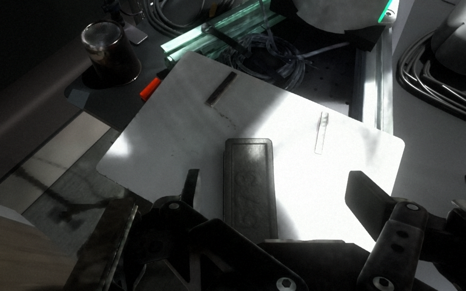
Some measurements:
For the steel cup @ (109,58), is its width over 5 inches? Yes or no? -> no
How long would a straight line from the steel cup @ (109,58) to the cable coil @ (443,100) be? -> approximately 19.4 inches
